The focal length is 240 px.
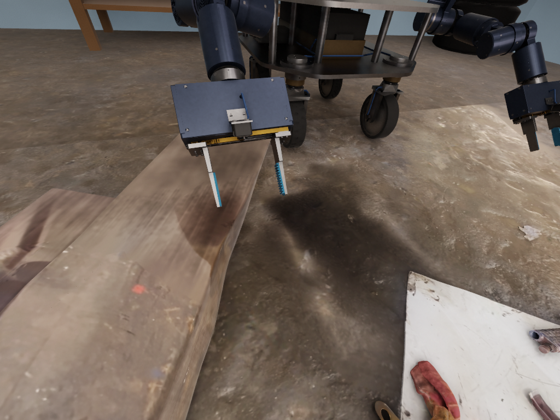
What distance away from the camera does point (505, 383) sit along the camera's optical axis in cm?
36.7

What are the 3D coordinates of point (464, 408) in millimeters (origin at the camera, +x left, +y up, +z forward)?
(-267, -288, 342)

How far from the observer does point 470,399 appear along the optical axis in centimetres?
35.0

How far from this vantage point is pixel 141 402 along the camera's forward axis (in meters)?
0.207

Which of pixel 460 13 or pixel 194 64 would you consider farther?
pixel 194 64

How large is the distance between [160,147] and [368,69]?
684mm

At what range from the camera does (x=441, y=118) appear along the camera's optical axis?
110.2 centimetres

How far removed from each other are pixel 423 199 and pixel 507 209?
0.779 feet

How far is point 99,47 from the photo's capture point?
151.7 cm

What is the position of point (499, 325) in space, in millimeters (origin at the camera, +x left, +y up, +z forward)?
(-399, -211, 430)

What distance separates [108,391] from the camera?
0.208m

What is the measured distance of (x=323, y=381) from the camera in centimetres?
35.7

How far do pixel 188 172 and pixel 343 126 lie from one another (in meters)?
0.744

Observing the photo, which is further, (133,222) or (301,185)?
(301,185)

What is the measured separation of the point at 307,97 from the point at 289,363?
66.6 centimetres

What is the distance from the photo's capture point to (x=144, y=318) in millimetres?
254

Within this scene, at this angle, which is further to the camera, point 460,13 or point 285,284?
point 460,13
